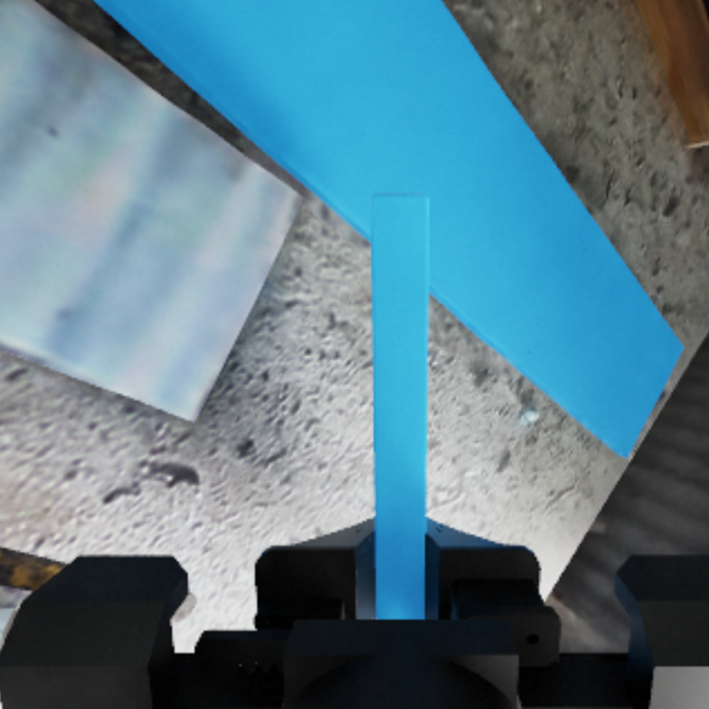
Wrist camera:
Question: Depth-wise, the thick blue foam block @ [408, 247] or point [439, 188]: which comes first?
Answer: thick blue foam block @ [408, 247]

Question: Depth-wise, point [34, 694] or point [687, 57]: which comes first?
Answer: point [34, 694]

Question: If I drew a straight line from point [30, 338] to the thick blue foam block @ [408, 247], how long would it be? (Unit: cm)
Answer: 26.5

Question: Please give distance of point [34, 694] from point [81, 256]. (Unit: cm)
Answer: 25.5

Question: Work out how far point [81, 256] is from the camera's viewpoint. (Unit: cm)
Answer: 30.0

